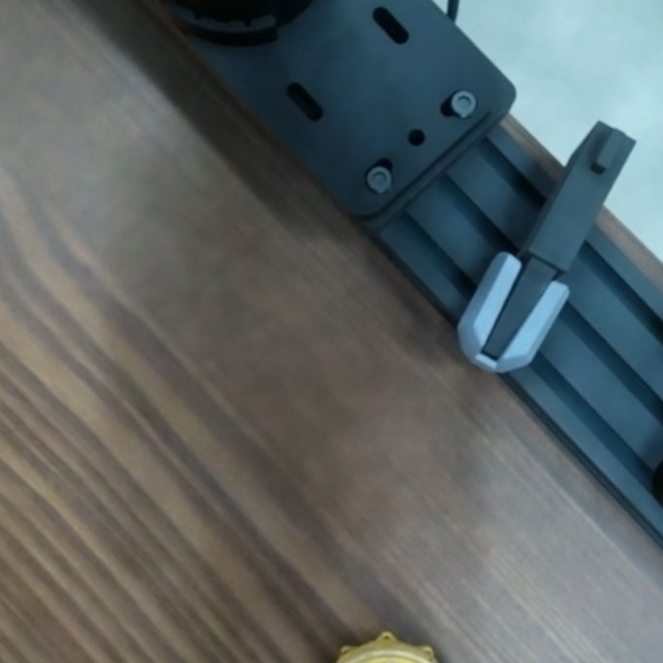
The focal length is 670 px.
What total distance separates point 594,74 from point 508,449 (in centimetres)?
95.8

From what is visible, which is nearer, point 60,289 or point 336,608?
point 336,608

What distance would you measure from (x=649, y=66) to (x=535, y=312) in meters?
0.994

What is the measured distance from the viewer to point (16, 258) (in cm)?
27.0

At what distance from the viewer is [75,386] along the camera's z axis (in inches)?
10.32

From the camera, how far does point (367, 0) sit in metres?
0.241

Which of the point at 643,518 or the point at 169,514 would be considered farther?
the point at 169,514

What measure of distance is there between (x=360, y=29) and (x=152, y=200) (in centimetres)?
10.0

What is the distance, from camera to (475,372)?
0.255 meters

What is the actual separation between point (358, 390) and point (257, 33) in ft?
0.420

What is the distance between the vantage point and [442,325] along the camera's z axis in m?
0.258

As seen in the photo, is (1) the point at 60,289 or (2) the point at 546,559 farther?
(1) the point at 60,289

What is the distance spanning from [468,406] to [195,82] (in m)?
0.165

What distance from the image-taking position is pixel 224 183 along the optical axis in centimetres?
26.9

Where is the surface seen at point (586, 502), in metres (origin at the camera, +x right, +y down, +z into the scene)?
(0.097, 0.065, 0.246)

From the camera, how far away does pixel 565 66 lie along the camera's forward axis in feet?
3.411

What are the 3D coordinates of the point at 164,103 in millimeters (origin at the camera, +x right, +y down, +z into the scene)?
(-64, -88, 275)

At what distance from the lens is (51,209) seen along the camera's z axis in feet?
0.891

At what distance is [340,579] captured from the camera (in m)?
0.247

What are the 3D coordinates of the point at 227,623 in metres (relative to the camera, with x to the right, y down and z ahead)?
(-0.039, 0.109, 0.248)

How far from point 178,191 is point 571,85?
3.060 ft
